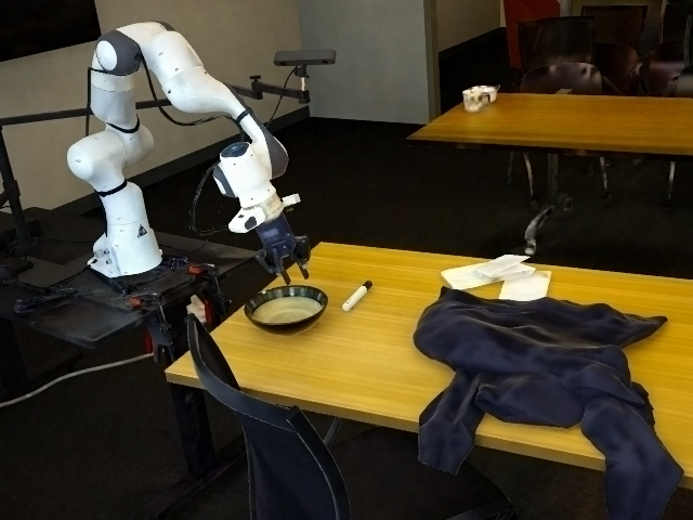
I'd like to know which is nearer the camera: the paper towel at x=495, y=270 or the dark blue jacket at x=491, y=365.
the dark blue jacket
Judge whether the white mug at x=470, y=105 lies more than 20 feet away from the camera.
no
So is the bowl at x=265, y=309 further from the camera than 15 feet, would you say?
no
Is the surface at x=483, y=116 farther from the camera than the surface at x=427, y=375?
yes
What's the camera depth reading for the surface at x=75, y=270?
roughly 7.8 feet
